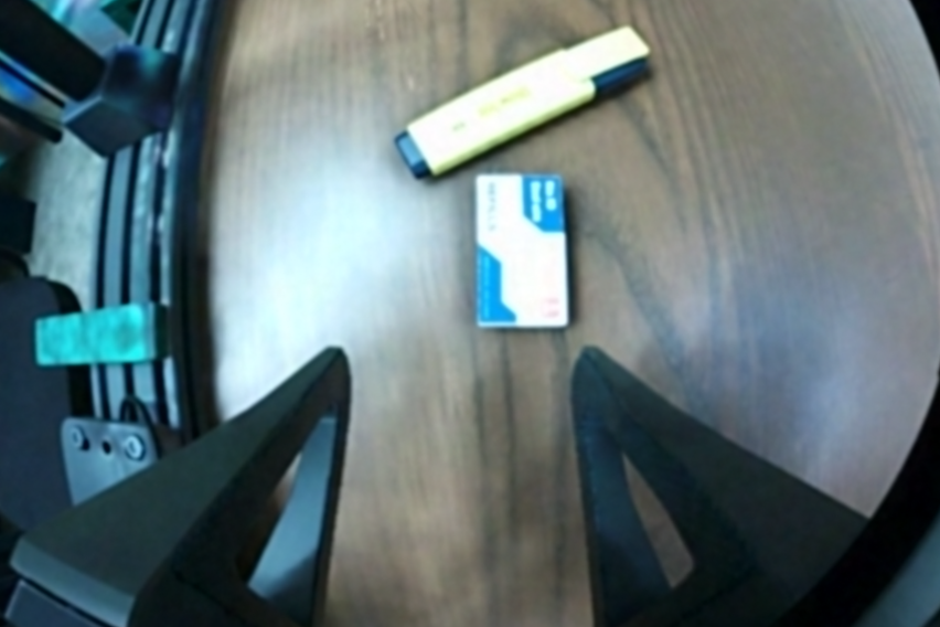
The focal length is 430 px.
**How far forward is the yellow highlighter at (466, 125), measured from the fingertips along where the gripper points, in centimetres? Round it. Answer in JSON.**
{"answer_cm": 9}

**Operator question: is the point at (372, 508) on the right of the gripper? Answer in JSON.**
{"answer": false}

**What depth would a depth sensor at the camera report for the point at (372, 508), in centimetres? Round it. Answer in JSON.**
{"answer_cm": 15}

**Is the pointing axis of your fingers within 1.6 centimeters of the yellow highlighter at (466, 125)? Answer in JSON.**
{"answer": false}

